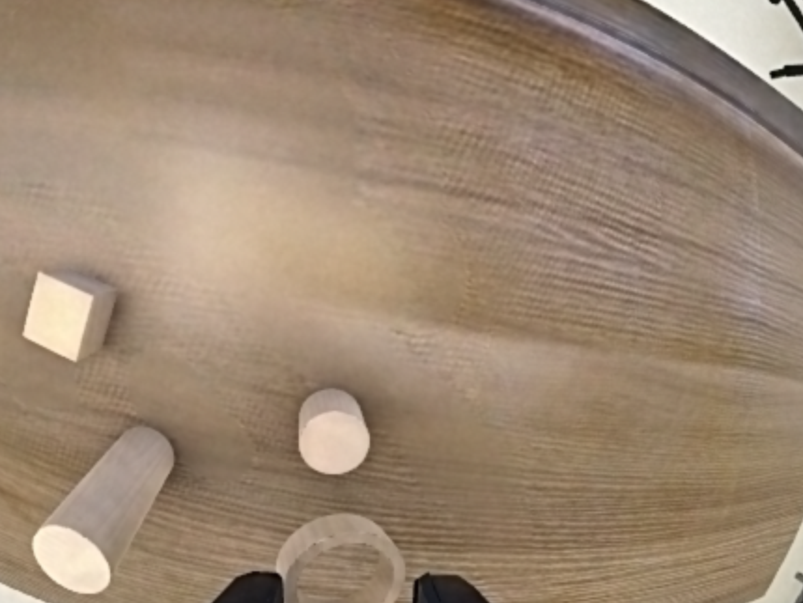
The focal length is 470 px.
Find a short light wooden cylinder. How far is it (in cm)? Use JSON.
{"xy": [344, 426], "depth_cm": 18.2}
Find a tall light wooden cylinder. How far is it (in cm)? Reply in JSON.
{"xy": [84, 566], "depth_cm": 11.7}
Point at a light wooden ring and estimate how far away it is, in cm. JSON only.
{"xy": [340, 531], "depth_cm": 13.1}
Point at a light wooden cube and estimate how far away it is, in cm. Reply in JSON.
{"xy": [77, 329], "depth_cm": 17.3}
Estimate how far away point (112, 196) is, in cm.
19.8
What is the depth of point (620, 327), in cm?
22.1
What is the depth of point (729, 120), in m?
0.22
